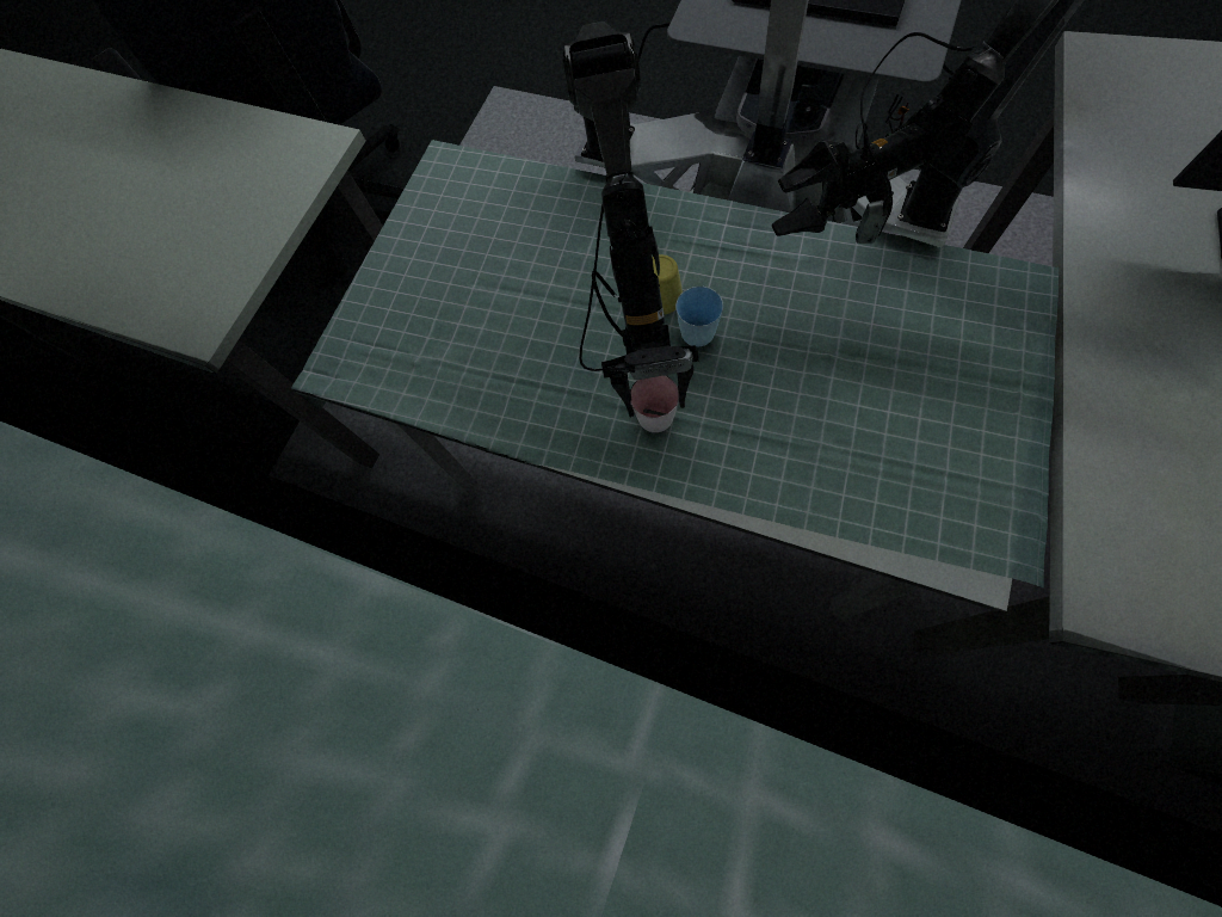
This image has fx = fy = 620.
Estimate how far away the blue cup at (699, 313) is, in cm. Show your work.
Actual size ~ 9.6 cm
Edge pixels: (699, 286), (699, 345)
Apparent size = 345 - 286 = 59 px
Depth = focal length * actual size / apparent size = 620 * 9.6 / 59 = 100.9 cm
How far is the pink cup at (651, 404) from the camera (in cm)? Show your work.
Actual size ~ 7.6 cm
Edge pixels: (633, 408), (678, 400)
Apparent size = sqrt((678 - 633)**2 + (408 - 400)**2) = 46 px
Depth = focal length * actual size / apparent size = 620 * 7.6 / 46 = 102.4 cm
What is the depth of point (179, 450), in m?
1.93
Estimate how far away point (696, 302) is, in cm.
104.1
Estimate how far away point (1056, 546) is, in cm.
90.7
